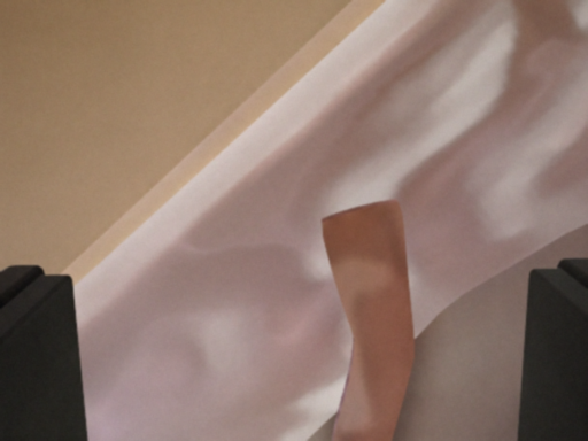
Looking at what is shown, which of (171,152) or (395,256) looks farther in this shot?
(395,256)

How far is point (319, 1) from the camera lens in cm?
11.8

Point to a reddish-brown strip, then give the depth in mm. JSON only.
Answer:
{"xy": [373, 314], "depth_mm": 163}

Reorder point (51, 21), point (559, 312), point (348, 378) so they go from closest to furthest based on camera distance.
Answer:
point (559, 312) < point (51, 21) < point (348, 378)

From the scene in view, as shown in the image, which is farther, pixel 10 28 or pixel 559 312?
pixel 10 28

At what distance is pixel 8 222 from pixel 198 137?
4.2cm

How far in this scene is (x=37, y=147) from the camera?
0.127 metres

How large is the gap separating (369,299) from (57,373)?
4.08 inches

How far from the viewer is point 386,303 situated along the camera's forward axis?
161mm

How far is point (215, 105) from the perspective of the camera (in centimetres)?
12.5

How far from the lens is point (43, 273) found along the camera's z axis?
70mm

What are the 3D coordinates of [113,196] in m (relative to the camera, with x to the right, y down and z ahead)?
(-0.036, -0.005, 0.133)

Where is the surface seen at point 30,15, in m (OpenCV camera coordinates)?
(-0.045, -0.035, 0.116)

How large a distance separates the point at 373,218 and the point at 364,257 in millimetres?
11

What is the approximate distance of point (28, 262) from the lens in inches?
5.45

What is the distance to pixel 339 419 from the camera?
180mm

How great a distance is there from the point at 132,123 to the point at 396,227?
6.1 centimetres

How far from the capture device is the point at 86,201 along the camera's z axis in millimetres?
133
